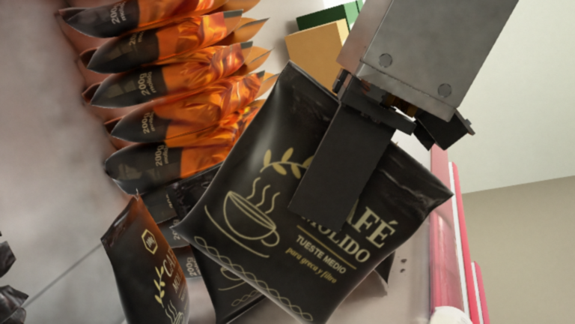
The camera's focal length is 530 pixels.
Measured from the camera, the spot at pixel (x=273, y=244) is 11.5 inches away.
In the comparison between the spot at pixel (x=192, y=225) and the black coffee bag seen at (x=135, y=253), the closer to the camera is the spot at pixel (x=192, y=225).
The image puts the spot at pixel (x=254, y=226) at a depth of 11.4 inches.
The z-distance from the camera to the spot at pixel (x=423, y=217) is 11.8 inches.
The spot at pixel (x=402, y=182) is at a depth of 11.7 inches.
Seen from the camera, the spot at pixel (x=347, y=239) lies at a depth of 11.5 inches.
